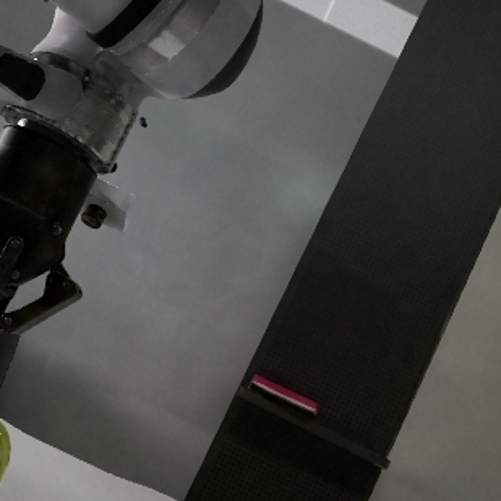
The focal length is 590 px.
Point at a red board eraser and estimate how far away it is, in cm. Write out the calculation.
Location: (256, 381)
Edge pixels: (251, 380), (316, 413)
Size in pixels = √((316 - 251)² + (413 - 380)²) = 73 px
True size ≈ 13.4 cm
Depth = focal length × true size / size in pixels = 590 × 13.4 / 73 = 108.3 cm
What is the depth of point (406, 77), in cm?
121.6
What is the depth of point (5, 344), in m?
0.985
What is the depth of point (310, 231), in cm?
117.8
